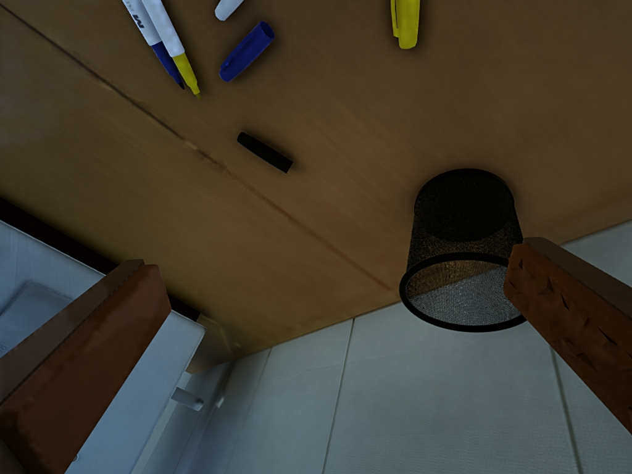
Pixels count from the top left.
A string stretched from the black mesh pen holder seen at (478, 199) to the yellow cap seen at (411, 13) would measure 0.129 metres.
Straight-line distance, the blue cap seen at (257, 44) to the yellow marker seen at (161, 19): 0.074 metres.
Between the yellow cap seen at (411, 13) and the yellow marker seen at (161, 19), the greater distance from the camera belongs to the yellow marker.
Along the camera's viewing axis, the spot at (401, 13) is 0.186 metres out.
